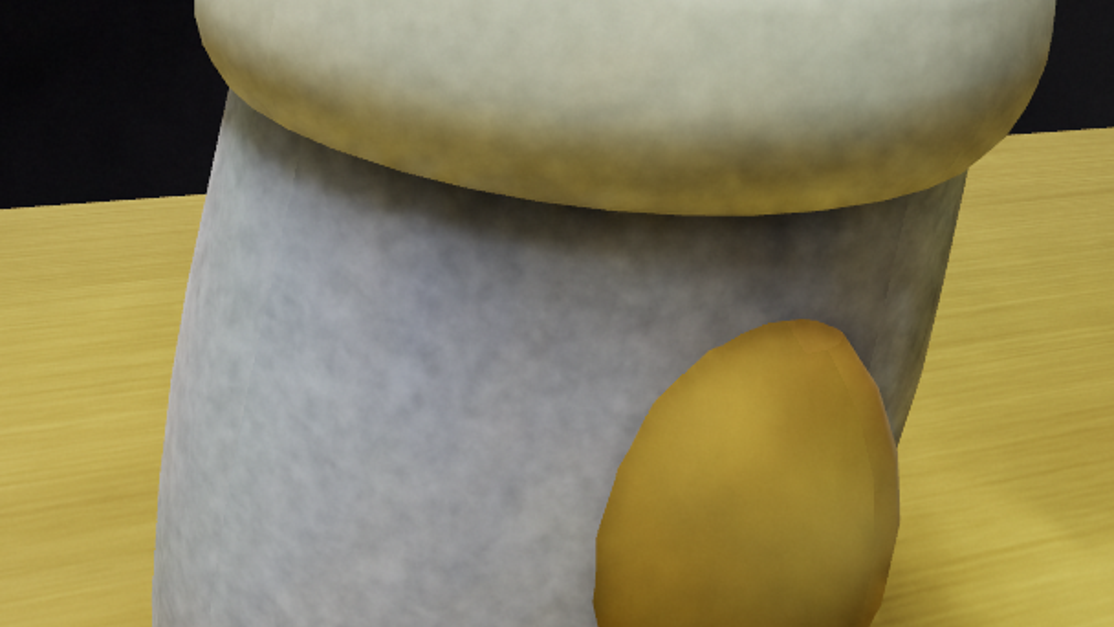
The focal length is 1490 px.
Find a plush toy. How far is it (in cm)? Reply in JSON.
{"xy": [667, 226], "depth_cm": 16.0}
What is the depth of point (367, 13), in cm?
15.3
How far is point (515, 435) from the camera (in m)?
0.165
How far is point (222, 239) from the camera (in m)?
0.183
